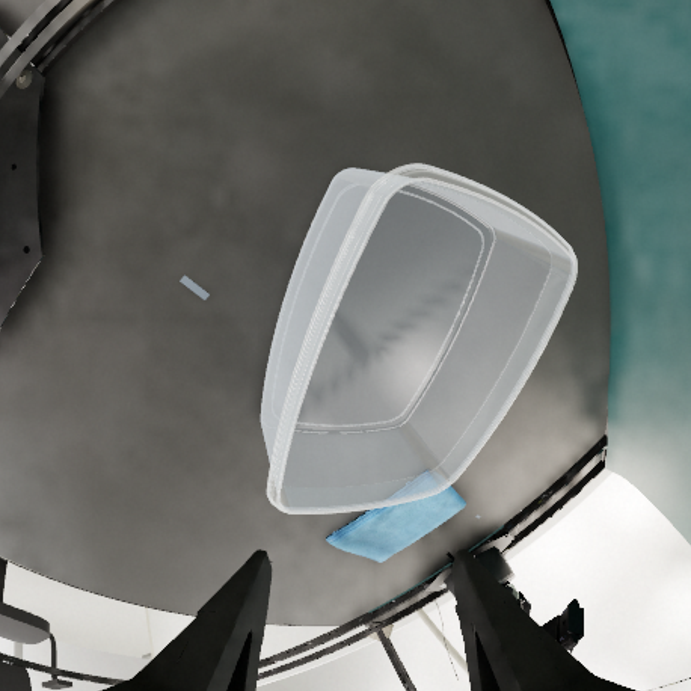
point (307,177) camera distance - 178 mm
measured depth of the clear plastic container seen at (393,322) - 249 mm
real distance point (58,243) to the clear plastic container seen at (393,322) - 213 mm
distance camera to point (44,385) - 177 mm
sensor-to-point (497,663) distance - 60 mm
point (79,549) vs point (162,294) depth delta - 78 mm
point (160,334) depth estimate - 194 mm
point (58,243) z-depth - 144 mm
